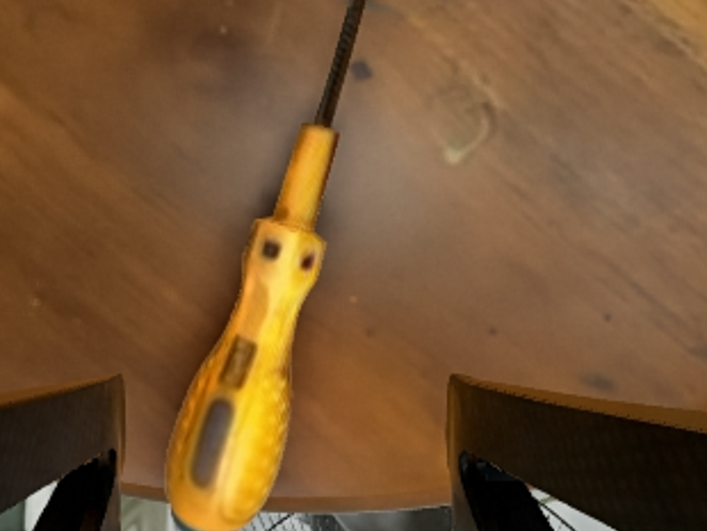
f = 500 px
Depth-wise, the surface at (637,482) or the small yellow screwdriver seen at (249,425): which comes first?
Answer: the surface at (637,482)
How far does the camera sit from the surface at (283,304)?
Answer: 13.1cm
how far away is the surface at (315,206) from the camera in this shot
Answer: 13.4cm
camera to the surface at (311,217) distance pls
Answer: 13.3cm
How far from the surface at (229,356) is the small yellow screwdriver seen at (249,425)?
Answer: 1.7cm
